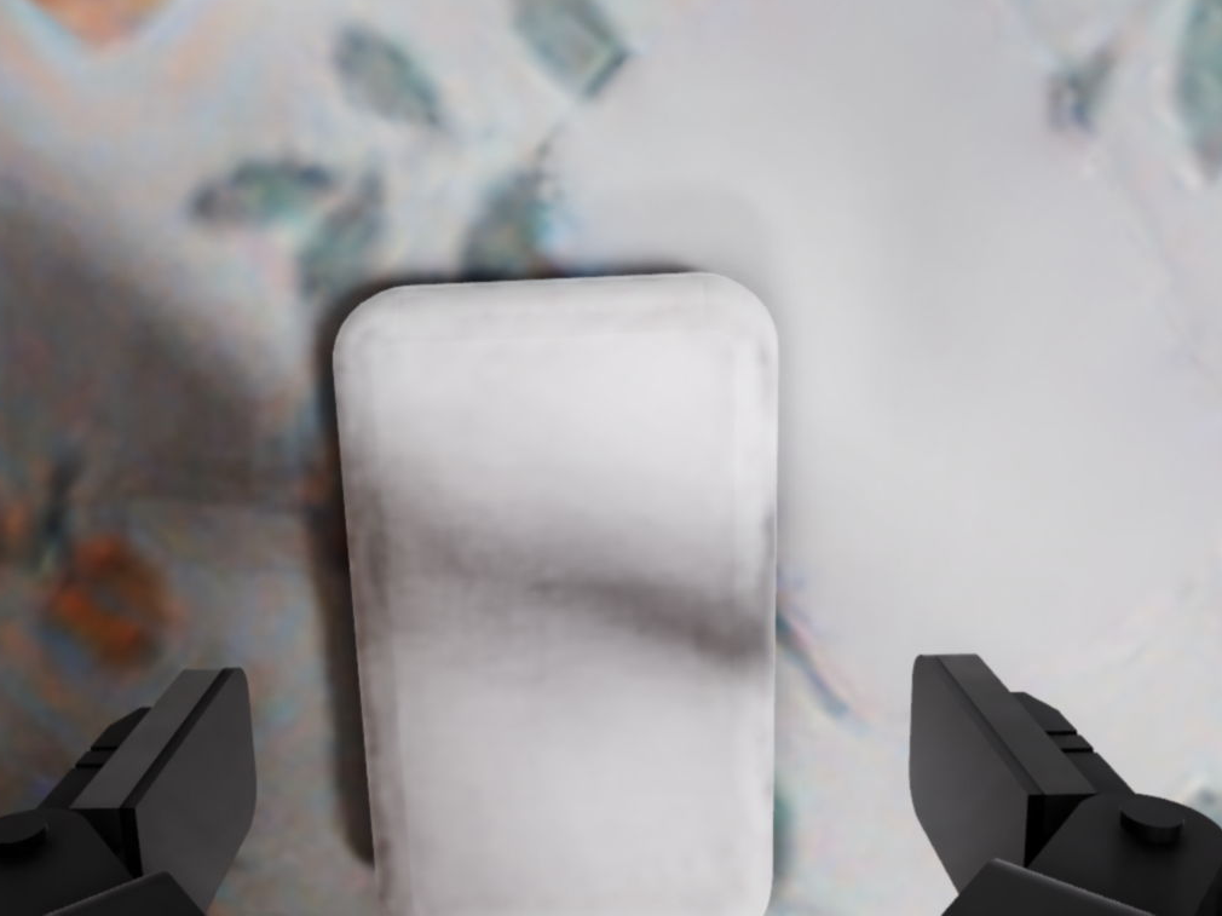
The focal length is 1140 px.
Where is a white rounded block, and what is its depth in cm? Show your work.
Pixel: (581, 767)
Opposite edges: (352, 594), (775, 594)
Apparent span = 775 - 352 = 423 px
True span ≈ 6.4 cm
Distance from the camera = focal length * true span / apparent span = 1140 * 6.4 / 423 = 17.2 cm
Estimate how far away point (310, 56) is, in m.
0.18
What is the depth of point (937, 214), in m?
0.18
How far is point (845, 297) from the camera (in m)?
0.18
